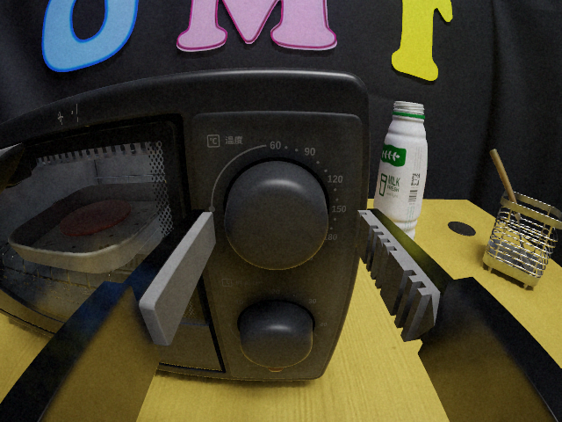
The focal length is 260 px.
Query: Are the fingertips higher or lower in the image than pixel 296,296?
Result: Higher
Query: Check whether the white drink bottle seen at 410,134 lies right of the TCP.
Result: Yes
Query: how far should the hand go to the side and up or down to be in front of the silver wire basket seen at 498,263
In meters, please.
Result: 0.291 m to the right; 0.120 m down
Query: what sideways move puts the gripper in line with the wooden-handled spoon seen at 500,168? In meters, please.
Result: 0.312 m to the right
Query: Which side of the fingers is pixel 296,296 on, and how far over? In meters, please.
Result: 0.005 m to the right
